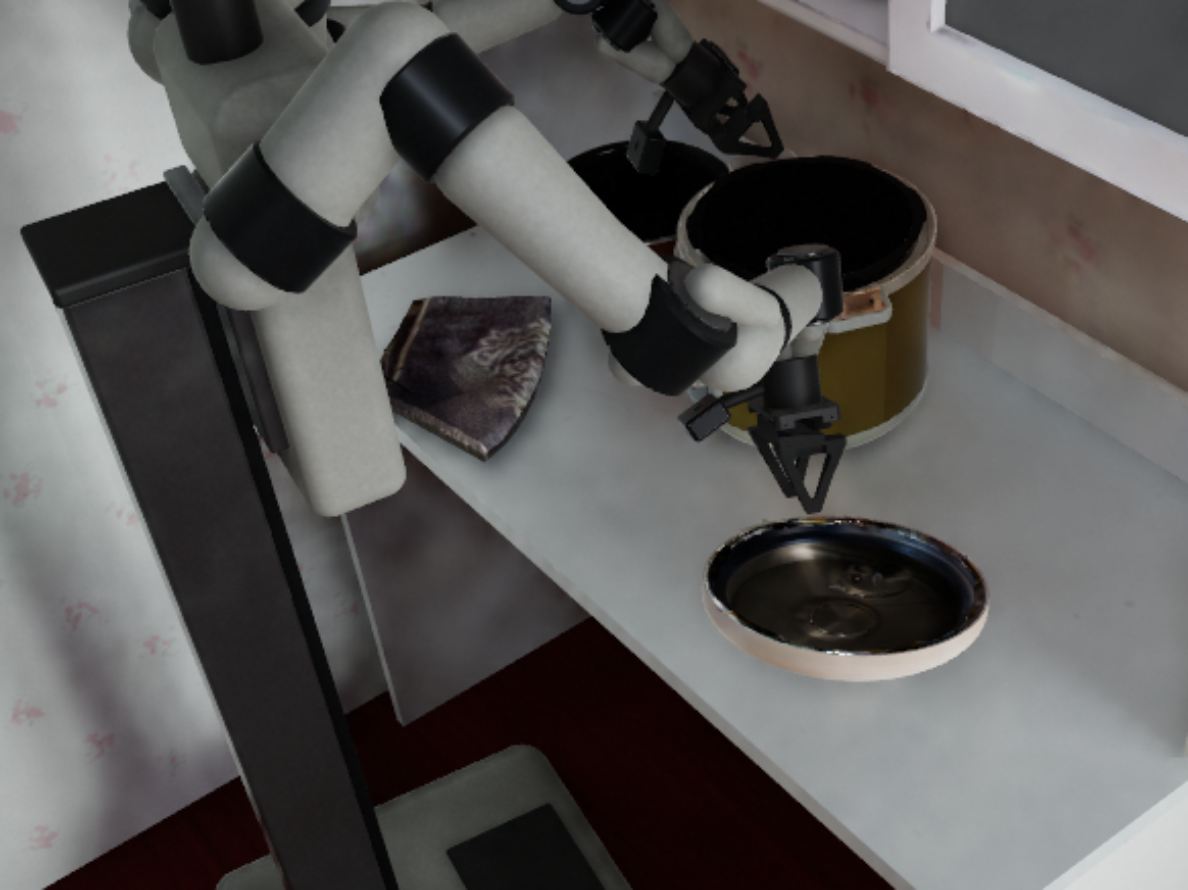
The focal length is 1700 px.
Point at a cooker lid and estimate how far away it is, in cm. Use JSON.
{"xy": [795, 611], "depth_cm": 158.7}
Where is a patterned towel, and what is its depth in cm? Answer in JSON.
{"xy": [484, 394], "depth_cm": 189.2}
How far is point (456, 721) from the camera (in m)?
2.600
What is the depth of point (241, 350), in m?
1.391
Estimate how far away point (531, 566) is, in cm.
258.4
